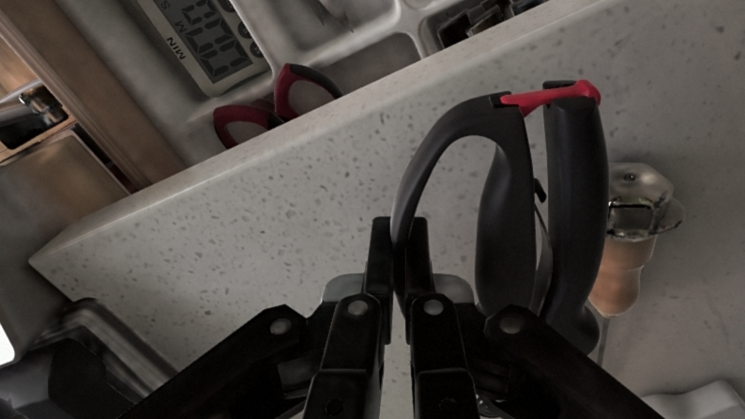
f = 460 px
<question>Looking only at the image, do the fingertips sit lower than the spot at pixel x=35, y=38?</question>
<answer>yes</answer>
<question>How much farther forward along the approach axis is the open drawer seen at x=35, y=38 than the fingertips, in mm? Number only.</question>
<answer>134</answer>
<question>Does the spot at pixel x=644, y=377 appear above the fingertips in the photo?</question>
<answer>no</answer>
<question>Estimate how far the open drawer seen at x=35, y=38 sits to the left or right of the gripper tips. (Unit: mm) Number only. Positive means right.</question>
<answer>-205</answer>
